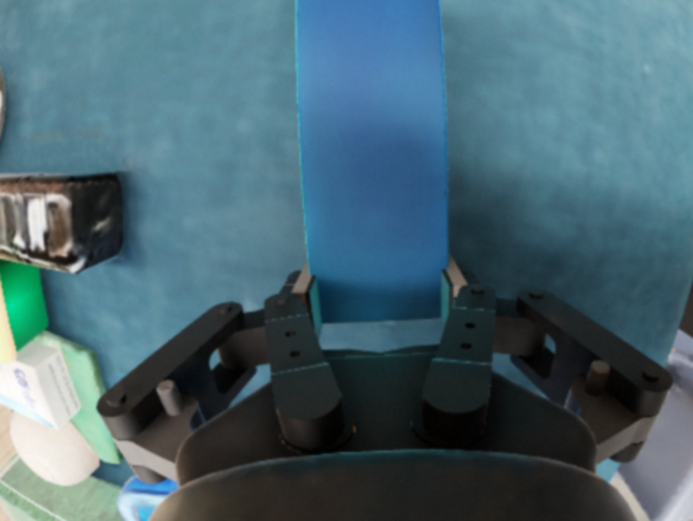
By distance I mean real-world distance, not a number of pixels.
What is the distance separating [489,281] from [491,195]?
0.056 m

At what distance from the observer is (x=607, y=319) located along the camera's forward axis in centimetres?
22.6

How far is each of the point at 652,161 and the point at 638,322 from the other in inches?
4.96

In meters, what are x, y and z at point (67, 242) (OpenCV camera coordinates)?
(-0.167, -0.010, 0.179)

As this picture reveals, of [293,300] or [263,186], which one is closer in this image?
[293,300]

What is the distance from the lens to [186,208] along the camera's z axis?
0.229m

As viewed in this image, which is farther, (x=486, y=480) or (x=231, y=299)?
(x=231, y=299)

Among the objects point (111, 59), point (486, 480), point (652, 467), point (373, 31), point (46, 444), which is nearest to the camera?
point (486, 480)

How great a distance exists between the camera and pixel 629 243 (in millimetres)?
210

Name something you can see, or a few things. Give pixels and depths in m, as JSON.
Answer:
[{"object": "white carton", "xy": [40, 368], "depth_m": 0.229}, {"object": "black container", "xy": [35, 207], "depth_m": 0.174}, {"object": "blue box", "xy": [389, 92], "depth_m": 0.119}]

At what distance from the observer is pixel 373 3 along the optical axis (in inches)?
4.32

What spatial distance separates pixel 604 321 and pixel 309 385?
256 mm

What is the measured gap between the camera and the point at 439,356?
7.5 cm

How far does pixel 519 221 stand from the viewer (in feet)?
0.702

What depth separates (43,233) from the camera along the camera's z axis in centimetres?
17.8

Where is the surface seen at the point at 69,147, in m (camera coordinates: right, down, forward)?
(-0.218, -0.085, 0.224)

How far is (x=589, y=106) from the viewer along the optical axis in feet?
0.621

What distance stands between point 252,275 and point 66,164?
181 mm
